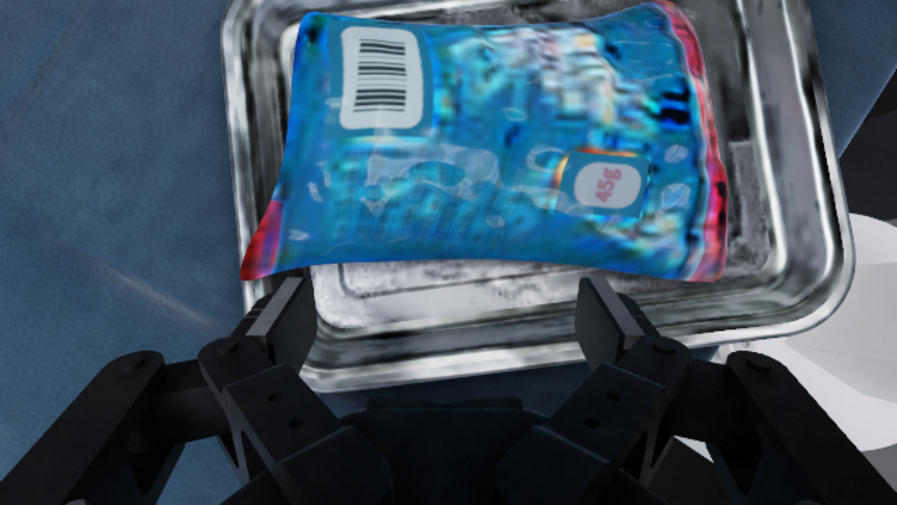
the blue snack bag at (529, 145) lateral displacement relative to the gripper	right 0.032 m
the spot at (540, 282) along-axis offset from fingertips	0.049 m
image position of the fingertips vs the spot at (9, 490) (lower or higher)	higher
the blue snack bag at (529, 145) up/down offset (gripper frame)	up 0.043 m
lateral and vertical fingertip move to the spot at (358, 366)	left 0.036 m; down 0.043 m
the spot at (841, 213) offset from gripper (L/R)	right 0.164 m
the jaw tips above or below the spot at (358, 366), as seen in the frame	above
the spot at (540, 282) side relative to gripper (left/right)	right
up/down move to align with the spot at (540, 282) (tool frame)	down 0.019 m
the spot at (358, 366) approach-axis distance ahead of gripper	0.020 m
